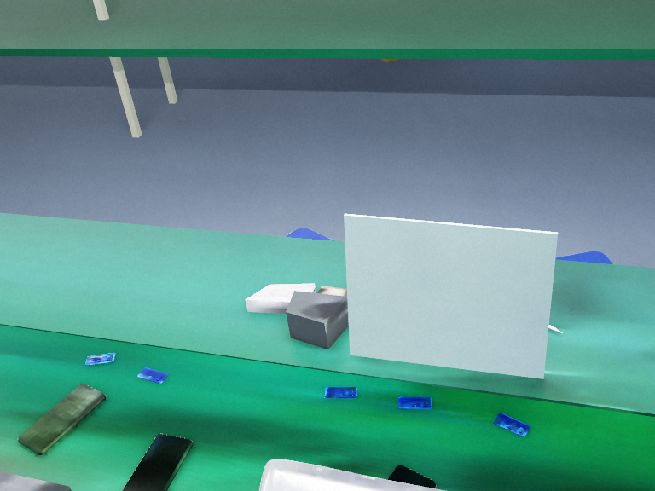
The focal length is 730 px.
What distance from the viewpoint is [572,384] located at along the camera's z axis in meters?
1.427

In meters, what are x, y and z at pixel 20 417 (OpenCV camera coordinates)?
(-0.642, 0.359, 1.524)

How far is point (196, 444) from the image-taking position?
141.1 cm

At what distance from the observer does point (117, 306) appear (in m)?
1.791

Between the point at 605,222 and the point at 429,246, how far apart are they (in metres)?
1.974

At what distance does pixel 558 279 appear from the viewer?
1.692m

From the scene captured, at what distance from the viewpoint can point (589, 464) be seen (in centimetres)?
127.8

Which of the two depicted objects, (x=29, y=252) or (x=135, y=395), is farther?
(x=29, y=252)

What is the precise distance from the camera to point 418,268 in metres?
1.344

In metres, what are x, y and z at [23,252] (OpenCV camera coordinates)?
(-0.850, 0.020, 2.041)

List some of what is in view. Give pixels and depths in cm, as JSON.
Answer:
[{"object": "black phone", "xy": [170, 454], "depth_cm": 138.5}, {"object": "upright rectangular panel", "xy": [457, 306], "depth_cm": 138.1}, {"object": "grey box", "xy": [305, 322], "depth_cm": 156.9}]

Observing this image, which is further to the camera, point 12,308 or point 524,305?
point 12,308

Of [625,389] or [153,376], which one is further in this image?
[153,376]

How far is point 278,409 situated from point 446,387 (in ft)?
1.114

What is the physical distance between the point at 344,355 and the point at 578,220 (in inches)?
72.05

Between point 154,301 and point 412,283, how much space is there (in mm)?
721

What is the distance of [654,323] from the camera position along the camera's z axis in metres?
1.539

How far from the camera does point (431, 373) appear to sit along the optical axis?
58.68 inches
